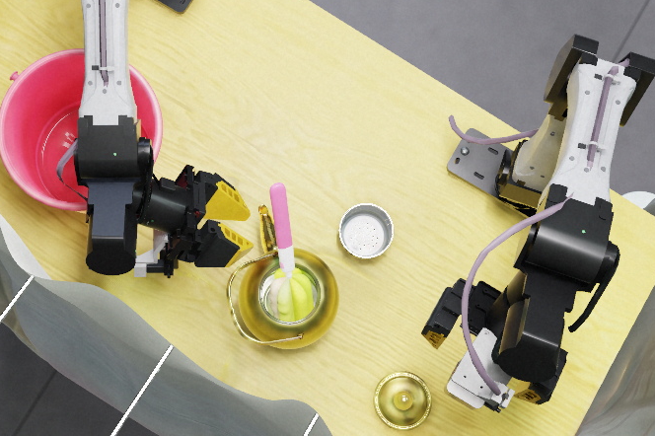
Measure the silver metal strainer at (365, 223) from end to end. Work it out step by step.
Physical span ≈ 7.6 cm
Edge pixels: (365, 203), (365, 259)
Apparent span = 259 − 203 = 56 px
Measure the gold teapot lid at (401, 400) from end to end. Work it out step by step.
Physical span ≈ 7.6 cm
Edge pixels: (381, 379), (423, 422)
Apparent span = √((423 − 381)² + (422 − 379)²) = 60 px
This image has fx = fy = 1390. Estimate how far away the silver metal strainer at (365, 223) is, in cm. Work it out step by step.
Depth = focal length × physical span ÷ apparent span = 1390 × 7.6 ÷ 56 = 188.6 cm
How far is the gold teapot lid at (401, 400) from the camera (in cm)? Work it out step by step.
Depth = focal length × physical span ÷ apparent span = 1390 × 7.6 ÷ 60 = 176.1 cm
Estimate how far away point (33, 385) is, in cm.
257.7
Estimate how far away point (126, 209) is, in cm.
158.6
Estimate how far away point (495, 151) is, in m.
1.898
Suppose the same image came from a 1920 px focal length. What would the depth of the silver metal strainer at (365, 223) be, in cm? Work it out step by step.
Depth = focal length × physical span ÷ apparent span = 1920 × 7.6 ÷ 56 = 260.6 cm
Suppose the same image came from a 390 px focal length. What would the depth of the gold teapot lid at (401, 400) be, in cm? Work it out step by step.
Depth = focal length × physical span ÷ apparent span = 390 × 7.6 ÷ 60 = 49.4 cm
